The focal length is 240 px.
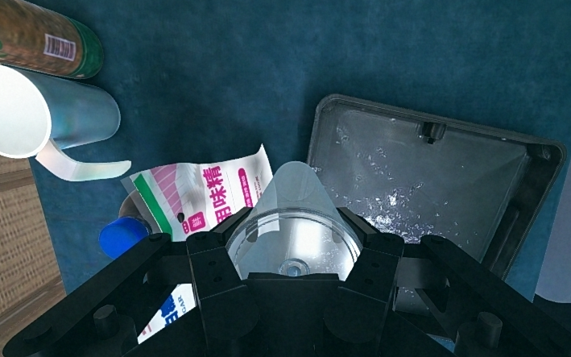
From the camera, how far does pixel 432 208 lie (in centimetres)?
31.6

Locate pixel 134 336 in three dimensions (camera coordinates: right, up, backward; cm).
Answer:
(-4.4, -4.6, -7.2)

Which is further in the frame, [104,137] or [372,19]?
[104,137]

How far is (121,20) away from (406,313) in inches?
20.79

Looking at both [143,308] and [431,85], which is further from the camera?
[431,85]

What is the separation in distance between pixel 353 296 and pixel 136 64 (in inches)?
13.49

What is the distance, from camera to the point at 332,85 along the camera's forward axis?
287 millimetres

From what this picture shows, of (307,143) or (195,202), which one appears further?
(307,143)

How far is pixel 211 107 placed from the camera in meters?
0.300

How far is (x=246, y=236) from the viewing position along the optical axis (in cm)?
9.8

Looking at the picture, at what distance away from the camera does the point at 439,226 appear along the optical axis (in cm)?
32.2

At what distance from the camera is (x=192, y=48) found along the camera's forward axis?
11.19 inches

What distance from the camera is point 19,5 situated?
20.6cm

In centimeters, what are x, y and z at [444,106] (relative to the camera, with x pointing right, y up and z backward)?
(18.9, 8.6, -28.8)

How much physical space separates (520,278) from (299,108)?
0.390 meters

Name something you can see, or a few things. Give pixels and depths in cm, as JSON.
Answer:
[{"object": "brown tea bottle", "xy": [32, 33], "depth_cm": 21.1}]

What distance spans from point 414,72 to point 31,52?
0.378m

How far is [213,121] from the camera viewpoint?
0.305m
